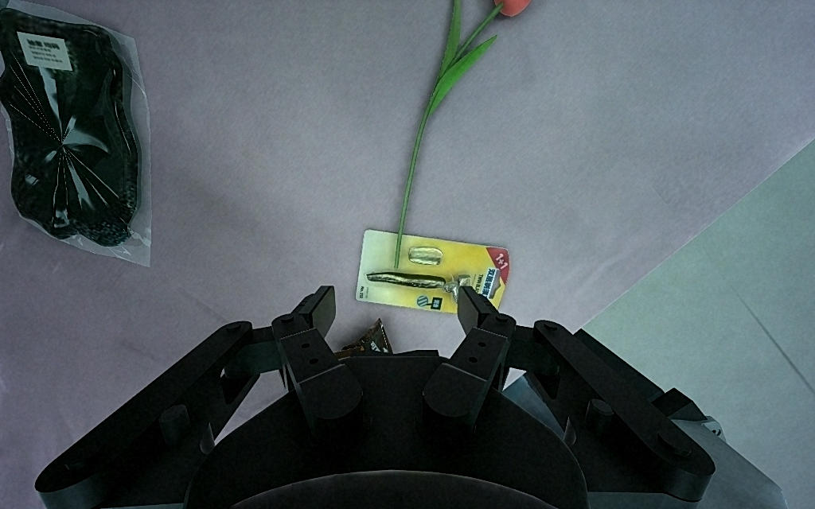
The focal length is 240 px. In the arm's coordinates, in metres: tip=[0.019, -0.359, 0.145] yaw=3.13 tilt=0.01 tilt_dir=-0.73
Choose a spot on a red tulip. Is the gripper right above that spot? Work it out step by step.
Red tulip: pixel (450, 73)
Going straight down, the gripper lands at: (399, 249)
Gap right in the image ~ 0.050 m
Gap up in the image ~ 0.185 m
Image right, in the arm's axes = (cos(yaw), sin(yaw)) = (cos(3.13), sin(3.13)) = (-1.000, 0.012)
Image up, in the arm's axes = (-sin(yaw), cos(yaw)) = (-0.012, -1.000)
Move = gap right * image right + gap up * image up = 0.050 * (-1.000, 0.012) + 0.185 * (-0.012, -1.000) = (-0.052, -0.184) m
Goal = tip + move = (0.019, -0.359) + (-0.052, -0.184) = (-0.033, -0.543) m
Length of the move = sqrt((-0.052)**2 + (-0.184)**2) = 0.191 m
Lined up (within 0.02 m)? 0.191 >= 0.02, so no
